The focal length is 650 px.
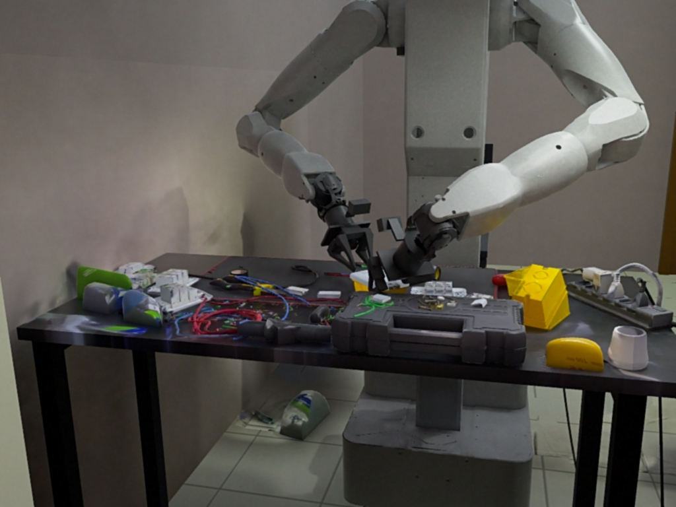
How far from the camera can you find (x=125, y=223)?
1.603 m

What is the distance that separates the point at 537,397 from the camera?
249.9 cm

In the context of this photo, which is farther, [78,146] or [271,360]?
[78,146]

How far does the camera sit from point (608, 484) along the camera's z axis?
3.461 ft

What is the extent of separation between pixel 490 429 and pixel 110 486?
0.995 m

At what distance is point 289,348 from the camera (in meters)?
1.115

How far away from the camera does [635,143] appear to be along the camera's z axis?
121.9 cm

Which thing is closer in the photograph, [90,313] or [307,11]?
[90,313]

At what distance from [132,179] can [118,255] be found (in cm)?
19.5

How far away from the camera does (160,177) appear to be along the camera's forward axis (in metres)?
1.756

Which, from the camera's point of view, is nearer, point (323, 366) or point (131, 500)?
point (323, 366)

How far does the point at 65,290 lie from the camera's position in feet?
4.549

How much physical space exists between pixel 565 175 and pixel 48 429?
110.2 centimetres

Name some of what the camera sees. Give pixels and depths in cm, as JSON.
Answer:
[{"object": "white plate", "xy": [179, 298], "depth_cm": 131.9}, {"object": "black tool case", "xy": [418, 333], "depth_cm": 104.4}, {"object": "white lamp holder", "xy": [630, 344], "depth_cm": 100.3}]

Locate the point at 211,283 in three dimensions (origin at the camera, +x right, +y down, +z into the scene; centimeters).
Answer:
(-28.1, 6.7, 144.6)

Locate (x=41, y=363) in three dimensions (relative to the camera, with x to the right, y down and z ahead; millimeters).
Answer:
(-570, 211, 1251)

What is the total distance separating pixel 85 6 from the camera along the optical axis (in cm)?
141.0

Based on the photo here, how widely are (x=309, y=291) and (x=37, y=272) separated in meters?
0.554
